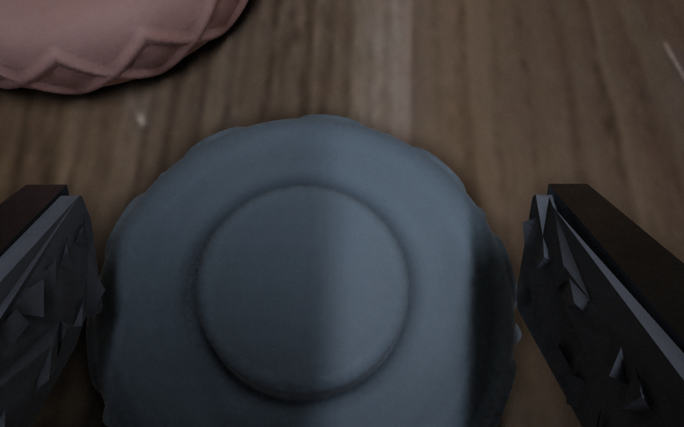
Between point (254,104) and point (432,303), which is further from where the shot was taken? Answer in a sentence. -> That would be point (254,104).
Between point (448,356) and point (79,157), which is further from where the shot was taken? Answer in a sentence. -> That would be point (79,157).
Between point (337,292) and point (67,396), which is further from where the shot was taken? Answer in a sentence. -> That would be point (67,396).
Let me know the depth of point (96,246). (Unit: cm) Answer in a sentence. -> It's roughly 10.2 centimeters from the lens.
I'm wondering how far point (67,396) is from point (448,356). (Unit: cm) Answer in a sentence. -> It comes to 5.8 centimeters.
